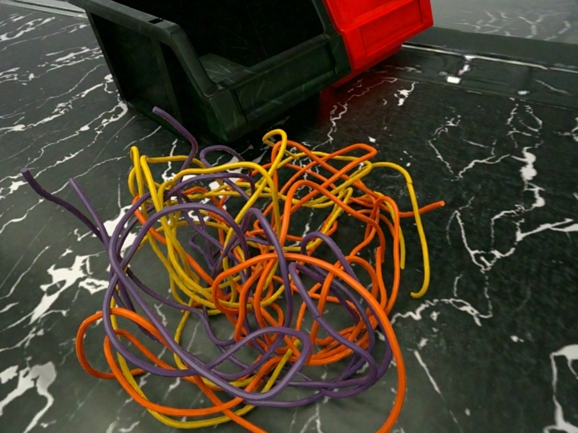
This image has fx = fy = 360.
Please report the distance between the lens and the orange cable at (x=325, y=193). -> The distance between the lens and the orange cable at (x=325, y=193) is 5.5 in.
quick q: the yellow cable at (x=408, y=183) under 10 in from the cam? Return a boolean. -> true
The purple cable at (x=252, y=335) from the orange cable at (x=325, y=193), distance? -> As the crow flies, the purple cable at (x=252, y=335) to the orange cable at (x=325, y=193) is 2.3 in.
How far away does the purple cable at (x=252, y=335) sit from the point where this was shot? -> Looking through the camera, the purple cable at (x=252, y=335) is about 4.8 in away.
Given pixel (x=546, y=352) and pixel (x=526, y=35), return the one farther from the camera. -> Between pixel (x=546, y=352) and pixel (x=526, y=35), the object deeper in the scene is pixel (x=526, y=35).
How far into the scene is pixel (x=258, y=374), counting from the camera? -> The depth of pixel (x=258, y=374) is 5.4 in.
Estimate the true distance between the yellow cable at (x=408, y=183) and pixel (x=268, y=85). -> In the real scene, the yellow cable at (x=408, y=183) and pixel (x=268, y=85) are separated by 4.5 in, point to point.
